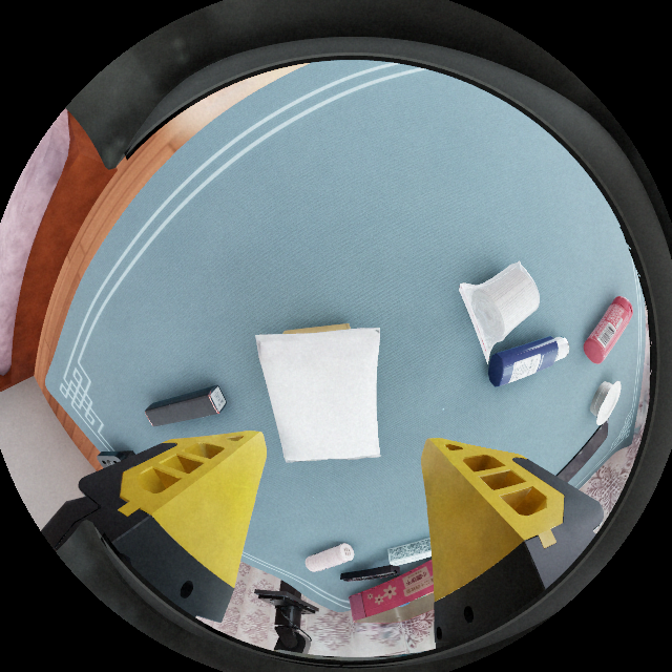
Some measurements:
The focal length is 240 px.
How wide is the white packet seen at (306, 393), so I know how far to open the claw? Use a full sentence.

Edge to edge, the white packet seen at (306, 393) spans 0.048 m.

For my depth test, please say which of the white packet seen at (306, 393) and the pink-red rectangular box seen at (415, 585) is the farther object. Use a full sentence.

Depth comparison of the white packet seen at (306, 393) and the pink-red rectangular box seen at (415, 585): the farther is the pink-red rectangular box.

